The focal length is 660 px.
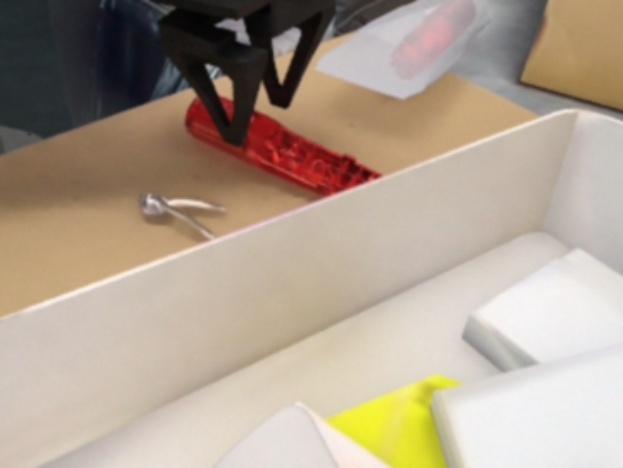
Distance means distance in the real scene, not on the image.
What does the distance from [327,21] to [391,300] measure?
0.181 m

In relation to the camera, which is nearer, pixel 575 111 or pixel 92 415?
pixel 92 415

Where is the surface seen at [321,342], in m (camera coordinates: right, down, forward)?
(0.004, 0.055, 0.339)

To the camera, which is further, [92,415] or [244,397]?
[244,397]

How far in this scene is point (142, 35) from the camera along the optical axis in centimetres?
78.9

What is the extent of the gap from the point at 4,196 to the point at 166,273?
20.2 cm

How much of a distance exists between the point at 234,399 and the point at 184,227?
0.428 feet

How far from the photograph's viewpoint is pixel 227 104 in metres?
0.448

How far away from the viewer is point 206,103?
40.8 cm

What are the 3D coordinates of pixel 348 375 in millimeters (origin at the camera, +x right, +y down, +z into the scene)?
(17, 68, 325)

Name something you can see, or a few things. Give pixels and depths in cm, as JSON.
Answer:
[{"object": "white rectangular block", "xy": [611, 408], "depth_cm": 28.4}]

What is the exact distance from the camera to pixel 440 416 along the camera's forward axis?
29.0cm

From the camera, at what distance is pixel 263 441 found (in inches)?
9.87

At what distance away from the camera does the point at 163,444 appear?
11.33 inches

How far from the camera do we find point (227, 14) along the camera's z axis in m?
0.339

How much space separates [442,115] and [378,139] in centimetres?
6.4

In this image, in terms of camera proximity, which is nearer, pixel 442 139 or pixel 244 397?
pixel 244 397

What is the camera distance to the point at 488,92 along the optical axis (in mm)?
551
